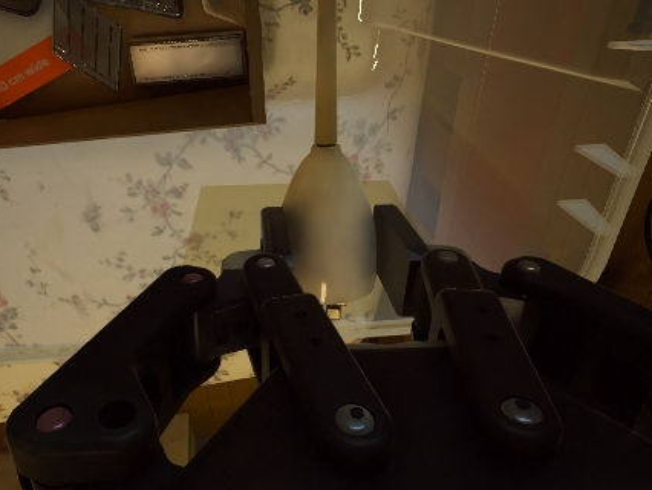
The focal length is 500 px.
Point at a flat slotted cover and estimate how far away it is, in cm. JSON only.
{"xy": [83, 22], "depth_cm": 35.8}
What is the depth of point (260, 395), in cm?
8.8
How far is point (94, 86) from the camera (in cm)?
42.4
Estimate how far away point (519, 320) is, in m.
0.12
